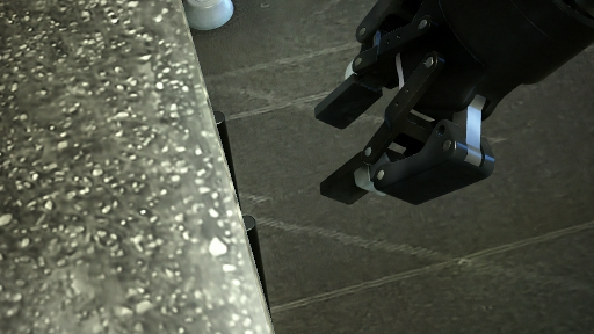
the surface at [396, 273] camera distance - 4 feet.
3D dist the surface at [346, 21] to the surface at [77, 291] - 4 feet.
measured depth of the surface at [255, 13] - 5 feet.
